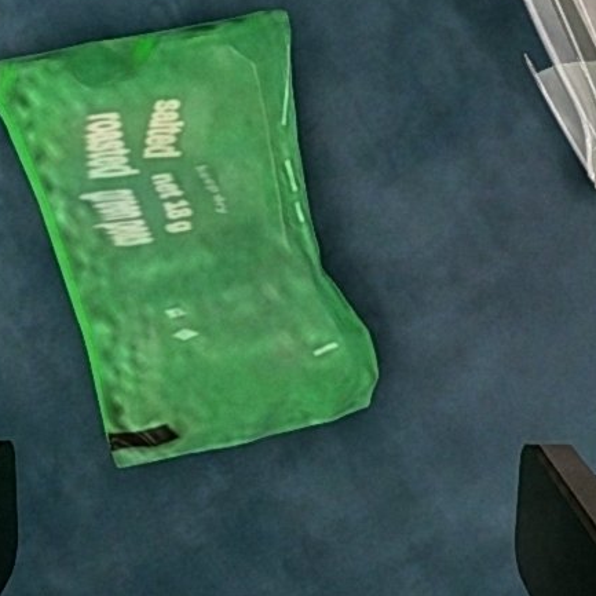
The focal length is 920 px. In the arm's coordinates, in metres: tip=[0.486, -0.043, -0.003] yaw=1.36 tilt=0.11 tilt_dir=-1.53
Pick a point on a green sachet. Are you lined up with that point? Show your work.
Green sachet: pixel (167, 146)
Going straight down, the gripper lands at: (303, 361)
Offset right in the image ~ -0.032 m
Offset up in the image ~ 0.048 m
Image right, in the arm's axes = (cos(yaw), sin(yaw)) = (cos(1.36), sin(1.36)) = (0.209, 0.978)
Image up, in the arm's axes = (-sin(yaw), cos(yaw)) = (-0.978, 0.209)
Move = offset right * image right + offset up * image up = -0.032 * (0.209, 0.978) + 0.048 * (-0.978, 0.209) = (-0.054, -0.021) m
Target = tip + move = (0.486, -0.043) + (-0.054, -0.021) = (0.432, -0.064) m
Distance to move = sqrt((-0.054)**2 + (-0.021)**2) = 0.058 m
Lined up (within 0.02 m)? 0.058 >= 0.02, so no
